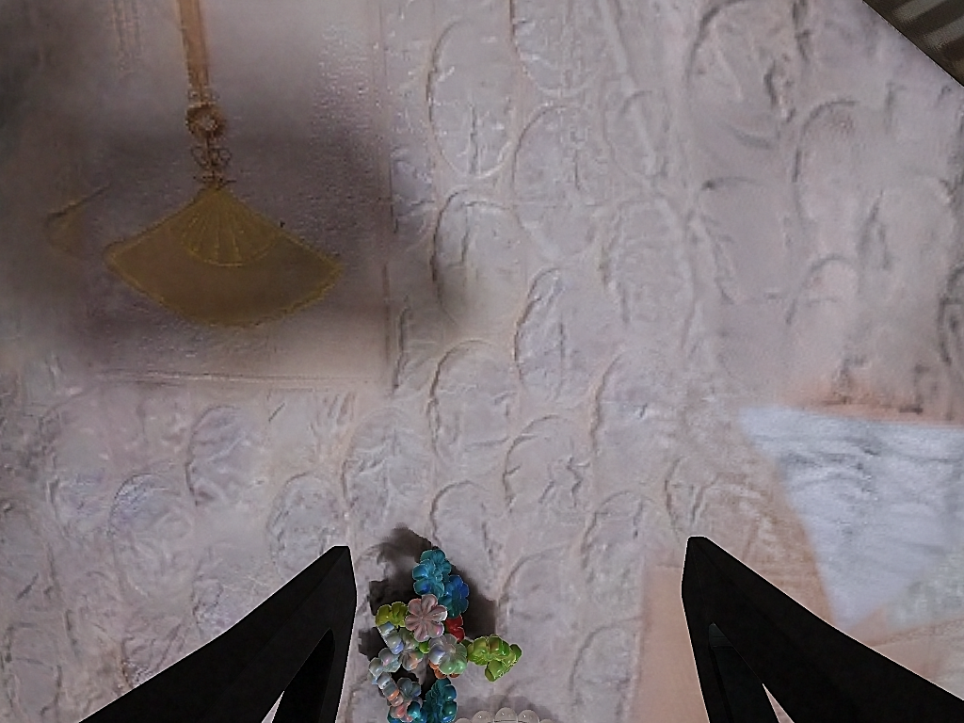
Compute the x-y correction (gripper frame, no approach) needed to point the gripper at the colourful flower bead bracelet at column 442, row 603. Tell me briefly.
Move 0.021 meters left and 0.067 meters down.
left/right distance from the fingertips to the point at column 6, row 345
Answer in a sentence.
The left/right displacement of the point at column 6, row 345 relative to the tool tip is 0.167 meters left.
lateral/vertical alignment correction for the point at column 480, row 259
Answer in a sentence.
The horizontal and vertical correction to target the point at column 480, row 259 is 0.010 meters left and 0.035 meters up.
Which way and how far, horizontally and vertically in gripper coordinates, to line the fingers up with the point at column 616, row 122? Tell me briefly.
The gripper should go 0.030 meters right and 0.074 meters up.
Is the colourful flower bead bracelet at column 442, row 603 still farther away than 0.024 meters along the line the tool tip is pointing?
yes
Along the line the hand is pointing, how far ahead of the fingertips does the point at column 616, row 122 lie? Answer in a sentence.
In the gripper's forward direction, the gap from the tips to the point at column 616, row 122 measures 0.105 meters.
